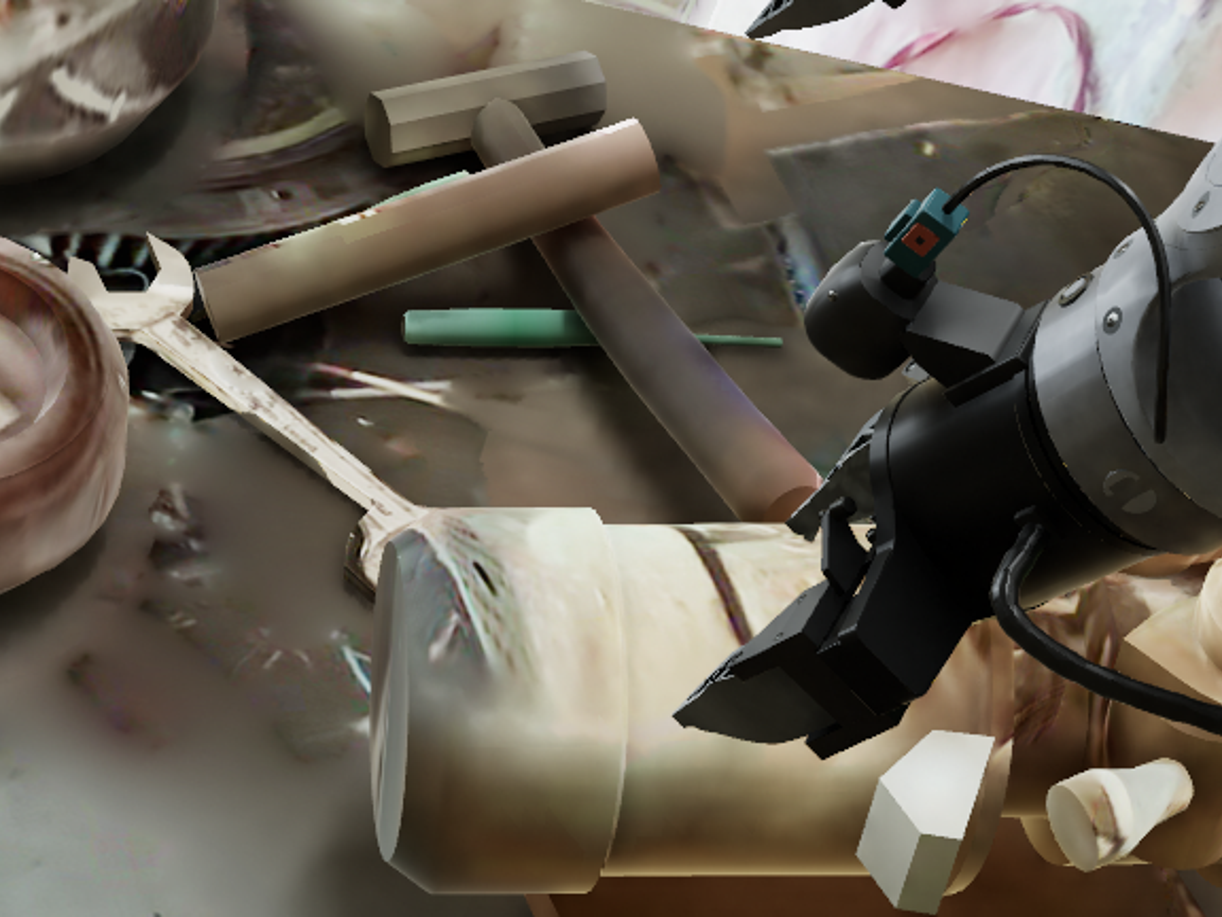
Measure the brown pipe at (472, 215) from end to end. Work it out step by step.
Real size: about 19.8 cm
Edges: (206, 307), (653, 153)
Size in the image = sqrt((653 - 206)^2 + (307 - 153)^2) = 473 px
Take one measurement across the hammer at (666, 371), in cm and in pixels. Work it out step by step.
Real size: about 3.3 cm
Edges: (639, 396), (700, 343)
Size in the image = sqrt((700 - 639)^2 + (396 - 343)^2) = 81 px
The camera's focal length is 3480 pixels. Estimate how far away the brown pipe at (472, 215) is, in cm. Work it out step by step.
Distance from the camera = focal length * real size / size in the image = 3480 * 19.8 / 473 = 145.7 cm
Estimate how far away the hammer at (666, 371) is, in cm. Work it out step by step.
Distance from the camera = focal length * real size / size in the image = 3480 * 3.3 / 81 = 141.8 cm
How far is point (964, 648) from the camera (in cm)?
115.9
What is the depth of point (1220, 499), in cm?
83.5
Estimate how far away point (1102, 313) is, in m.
0.84
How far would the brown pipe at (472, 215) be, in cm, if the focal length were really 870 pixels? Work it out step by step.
Distance from the camera = focal length * real size / size in the image = 870 * 19.8 / 473 = 36.4 cm
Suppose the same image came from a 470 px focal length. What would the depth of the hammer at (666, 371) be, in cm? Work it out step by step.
Distance from the camera = focal length * real size / size in the image = 470 * 3.3 / 81 = 19.1 cm
